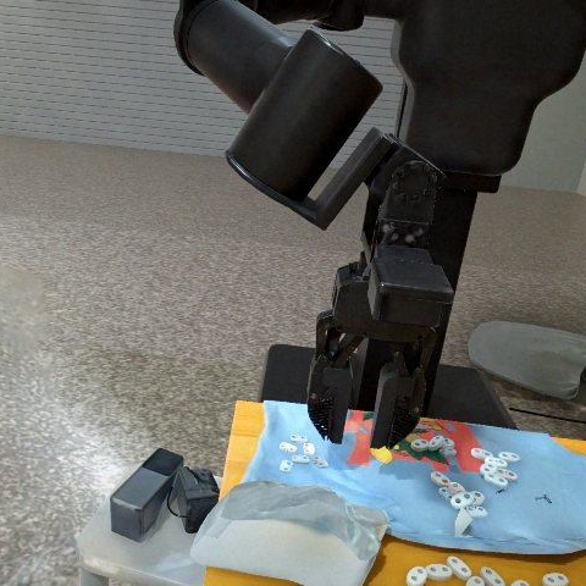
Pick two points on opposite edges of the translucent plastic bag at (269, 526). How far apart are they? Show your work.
True size ≈ 14.0 cm
Endpoints: (208, 514), (379, 548)
Size in the image = √((379 − 208)² + (548 − 514)²) = 174 px
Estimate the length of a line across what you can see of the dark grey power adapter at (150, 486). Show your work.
True size ≈ 13.9 cm
Endpoints: (116, 533), (175, 453)
Size in the image = √((175 − 116)² + (533 − 453)²) = 99 px
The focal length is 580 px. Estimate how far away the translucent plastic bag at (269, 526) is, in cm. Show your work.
Depth = focal length × true size ÷ size in the image = 580 × 14.0 ÷ 174 = 46.7 cm
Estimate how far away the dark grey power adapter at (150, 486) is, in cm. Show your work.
Depth = focal length × true size ÷ size in the image = 580 × 13.9 ÷ 99 = 81.4 cm
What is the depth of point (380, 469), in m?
0.598
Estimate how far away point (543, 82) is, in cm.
82.0
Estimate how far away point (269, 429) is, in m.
0.646
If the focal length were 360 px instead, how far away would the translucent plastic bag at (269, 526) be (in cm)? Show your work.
Depth = focal length × true size ÷ size in the image = 360 × 14.0 ÷ 174 = 29.0 cm
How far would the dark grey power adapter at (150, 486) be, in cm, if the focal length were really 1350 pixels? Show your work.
Depth = focal length × true size ÷ size in the image = 1350 × 13.9 ÷ 99 = 189.5 cm
